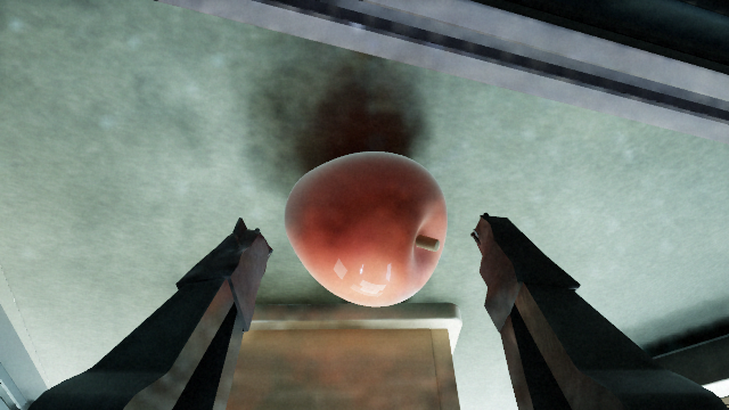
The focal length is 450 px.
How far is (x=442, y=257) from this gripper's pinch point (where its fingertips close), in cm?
7.4

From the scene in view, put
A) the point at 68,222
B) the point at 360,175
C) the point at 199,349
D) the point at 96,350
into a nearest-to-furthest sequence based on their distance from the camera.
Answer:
1. the point at 199,349
2. the point at 360,175
3. the point at 68,222
4. the point at 96,350

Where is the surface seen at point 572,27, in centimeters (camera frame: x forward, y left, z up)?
(11.3, -5.2, 4.4)

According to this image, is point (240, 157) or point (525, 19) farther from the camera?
point (240, 157)

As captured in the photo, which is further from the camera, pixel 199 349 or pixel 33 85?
pixel 33 85

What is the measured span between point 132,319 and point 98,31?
6.59 inches

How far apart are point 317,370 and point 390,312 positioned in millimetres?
46

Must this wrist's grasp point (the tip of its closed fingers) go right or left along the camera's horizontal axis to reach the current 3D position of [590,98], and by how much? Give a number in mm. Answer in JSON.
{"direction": "right", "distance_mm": 60}

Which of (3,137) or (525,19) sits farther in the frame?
(3,137)

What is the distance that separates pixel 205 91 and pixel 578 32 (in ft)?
0.36

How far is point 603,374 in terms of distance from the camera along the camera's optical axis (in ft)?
0.29

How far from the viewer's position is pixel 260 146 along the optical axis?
0.526 ft

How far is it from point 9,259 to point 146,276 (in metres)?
0.06

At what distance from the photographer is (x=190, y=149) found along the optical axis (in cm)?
16.1

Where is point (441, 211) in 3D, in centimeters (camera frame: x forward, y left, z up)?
(14.3, -2.4, -0.2)

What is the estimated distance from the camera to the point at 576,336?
0.10m

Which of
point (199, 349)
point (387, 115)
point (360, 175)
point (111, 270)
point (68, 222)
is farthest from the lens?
point (111, 270)

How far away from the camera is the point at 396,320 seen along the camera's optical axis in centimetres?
22.8

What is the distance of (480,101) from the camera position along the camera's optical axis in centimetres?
14.8

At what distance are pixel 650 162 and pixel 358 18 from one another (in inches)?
4.93

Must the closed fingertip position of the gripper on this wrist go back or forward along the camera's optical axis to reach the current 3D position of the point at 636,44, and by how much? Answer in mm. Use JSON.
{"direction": "back", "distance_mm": 27}

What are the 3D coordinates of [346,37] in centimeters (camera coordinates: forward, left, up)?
(11.2, 0.4, 4.2)

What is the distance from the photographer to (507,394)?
32.5cm

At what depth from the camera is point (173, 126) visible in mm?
154

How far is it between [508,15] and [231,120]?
9.2cm

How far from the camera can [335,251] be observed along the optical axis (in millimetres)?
129

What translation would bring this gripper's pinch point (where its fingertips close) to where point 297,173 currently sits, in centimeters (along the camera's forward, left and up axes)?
(2.6, 2.9, 2.2)
